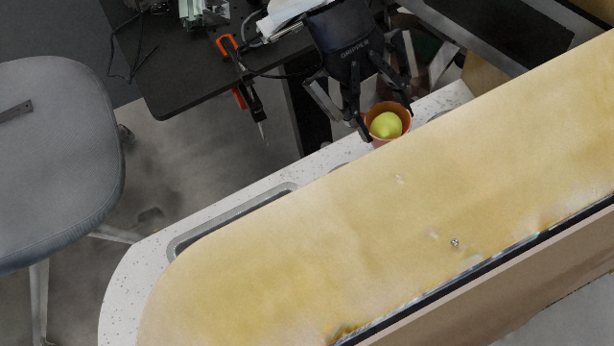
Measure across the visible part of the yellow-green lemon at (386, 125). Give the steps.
Physical size ≈ 3.8 cm
Edges: (370, 125), (401, 125)
Apparent size = 401 - 370 = 31 px
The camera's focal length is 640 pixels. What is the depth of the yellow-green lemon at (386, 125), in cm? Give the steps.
Depth = focal length * physical size / apparent size = 640 * 3.8 / 31 = 78.5 cm
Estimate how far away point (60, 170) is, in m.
1.273
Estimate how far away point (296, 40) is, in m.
1.051
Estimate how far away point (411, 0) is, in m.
0.927
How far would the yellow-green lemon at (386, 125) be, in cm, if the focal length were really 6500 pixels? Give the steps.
Depth = focal length * physical size / apparent size = 6500 * 3.8 / 31 = 796.8 cm
